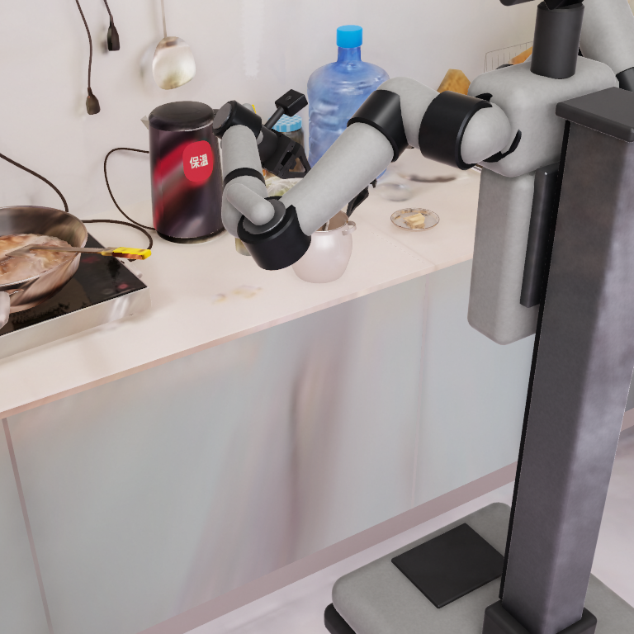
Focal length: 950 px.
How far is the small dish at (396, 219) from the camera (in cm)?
190.0
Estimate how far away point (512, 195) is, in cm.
134.5
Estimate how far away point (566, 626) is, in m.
1.690
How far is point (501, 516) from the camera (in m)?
2.050
